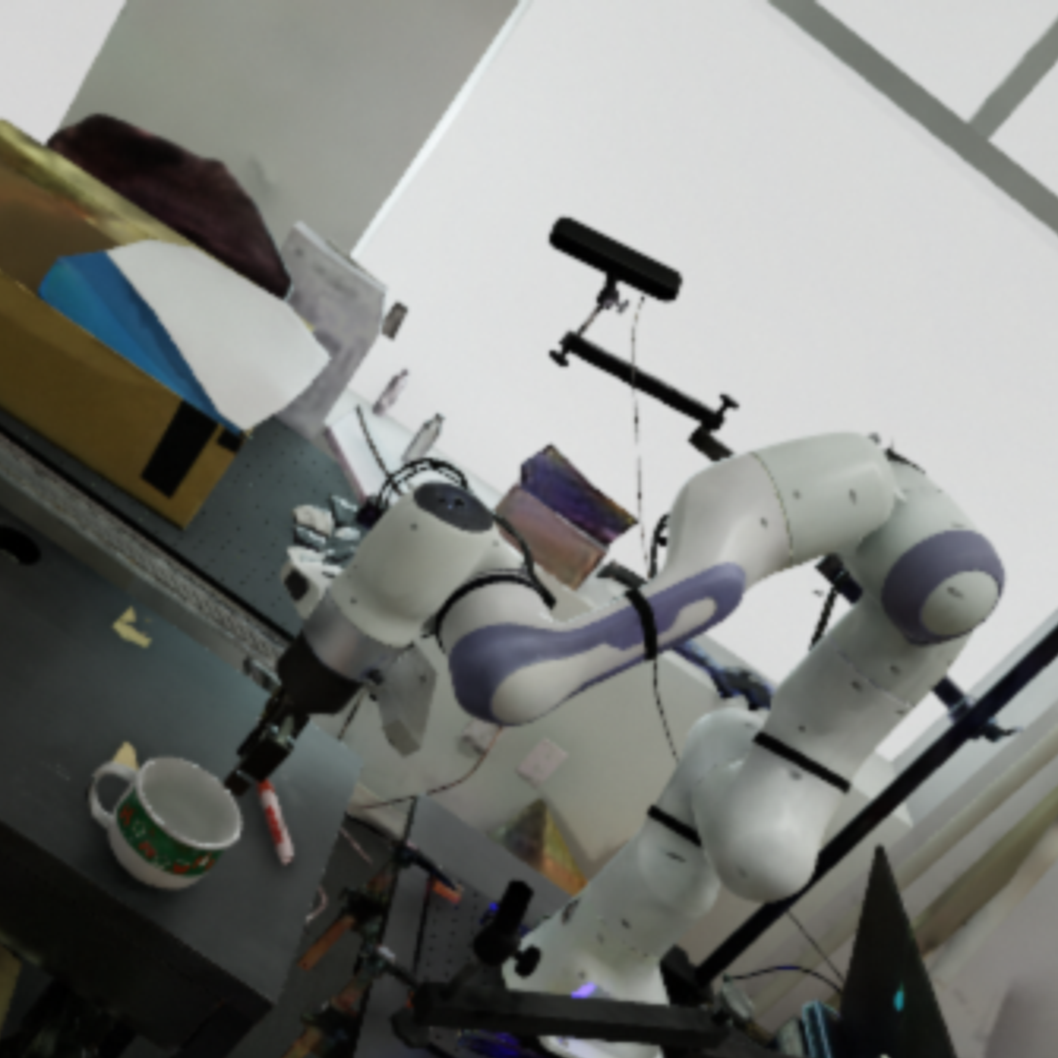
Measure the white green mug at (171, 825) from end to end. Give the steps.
Real size: about 14.1 cm
Edges: (110, 764), (211, 864)
Size in pixels = sqrt((211 - 110)^2 + (864 - 764)^2) = 142 px
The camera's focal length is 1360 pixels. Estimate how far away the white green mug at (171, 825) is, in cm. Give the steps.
Distance from the camera = focal length * real size / size in pixels = 1360 * 14.1 / 142 = 135.0 cm
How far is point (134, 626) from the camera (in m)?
1.711
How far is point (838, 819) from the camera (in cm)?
287.1
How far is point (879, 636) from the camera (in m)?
1.277
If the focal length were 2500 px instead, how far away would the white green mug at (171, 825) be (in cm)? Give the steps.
Distance from the camera = focal length * real size / size in pixels = 2500 * 14.1 / 142 = 248.2 cm
